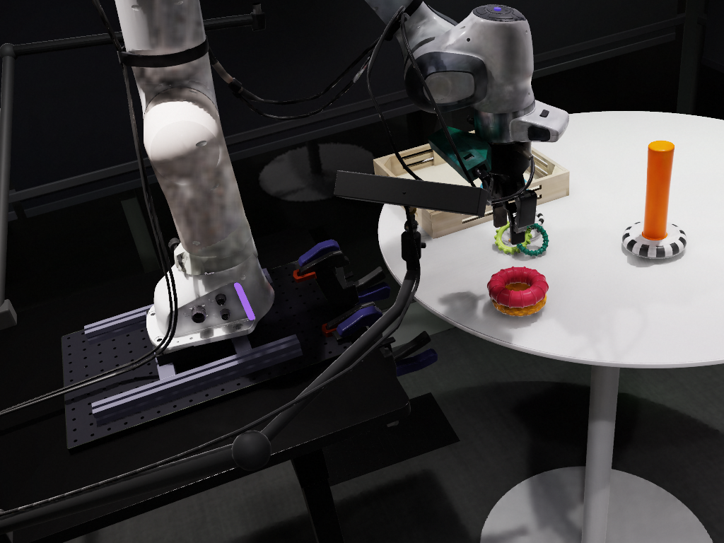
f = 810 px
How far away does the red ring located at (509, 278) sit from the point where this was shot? 1.32 meters.
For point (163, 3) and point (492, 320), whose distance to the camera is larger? Point (492, 320).
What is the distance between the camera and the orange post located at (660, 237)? 1.39 meters.
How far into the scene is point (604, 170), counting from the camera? 1.67 meters.
